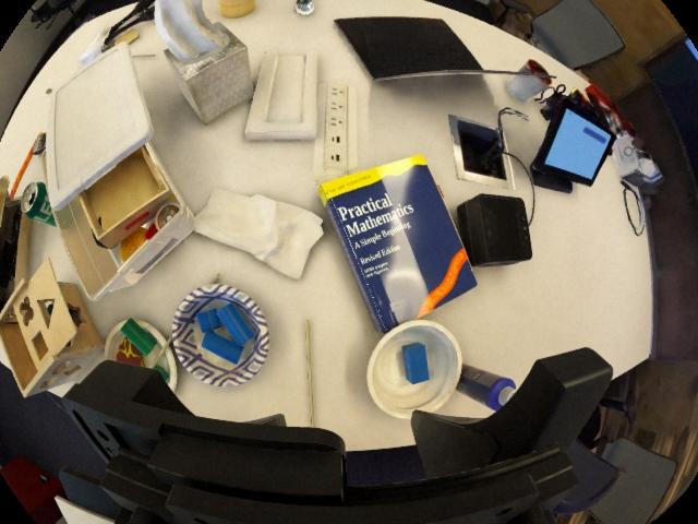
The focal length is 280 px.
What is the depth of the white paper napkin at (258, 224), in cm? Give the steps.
Actual span ≈ 8.6 cm
Edge pixels: (247, 250), (271, 199)
Span in the image = √((271 − 247)² + (250 − 199)²) = 56 px
Depth = focal length × actual span ÷ span in the image = 280 × 8.6 ÷ 56 = 43.0 cm
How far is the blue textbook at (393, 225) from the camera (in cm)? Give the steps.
Actual span ≈ 23.9 cm
Edge pixels: (370, 169), (429, 312)
Span in the image = √((429 − 370)² + (312 − 169)²) = 155 px
Depth = focal length × actual span ÷ span in the image = 280 × 23.9 ÷ 155 = 43.2 cm
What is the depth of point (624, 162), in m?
0.639
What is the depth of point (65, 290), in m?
0.306
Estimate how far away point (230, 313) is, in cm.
37.3
